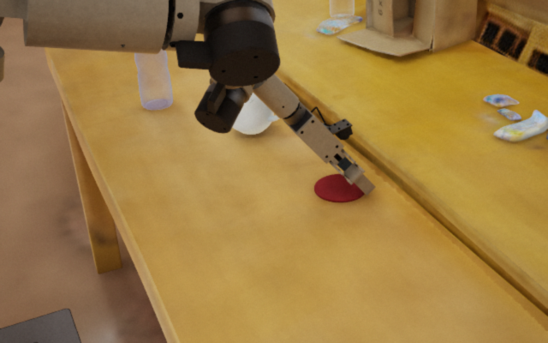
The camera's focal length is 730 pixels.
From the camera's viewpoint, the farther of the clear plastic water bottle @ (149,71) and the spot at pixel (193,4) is the clear plastic water bottle @ (149,71).
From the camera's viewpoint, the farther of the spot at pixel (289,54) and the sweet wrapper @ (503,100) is the spot at pixel (289,54).
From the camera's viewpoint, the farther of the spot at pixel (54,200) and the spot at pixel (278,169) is the spot at pixel (54,200).
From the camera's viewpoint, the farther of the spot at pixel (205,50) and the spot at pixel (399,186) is the spot at pixel (399,186).
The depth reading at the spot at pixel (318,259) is 108 cm.
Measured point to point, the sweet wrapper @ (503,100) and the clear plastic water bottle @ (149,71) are 71 cm apart.
